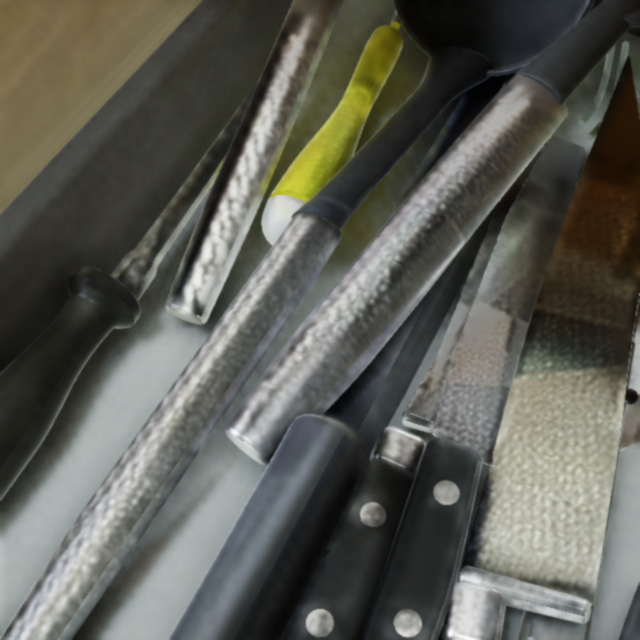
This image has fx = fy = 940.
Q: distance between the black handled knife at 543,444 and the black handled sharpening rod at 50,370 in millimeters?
approximately 148 millimeters
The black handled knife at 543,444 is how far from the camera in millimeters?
approximately 276 millimeters
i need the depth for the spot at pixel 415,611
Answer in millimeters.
approximately 249 millimeters
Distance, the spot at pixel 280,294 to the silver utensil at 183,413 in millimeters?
approximately 48 millimeters
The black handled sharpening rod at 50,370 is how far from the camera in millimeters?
approximately 280 millimeters
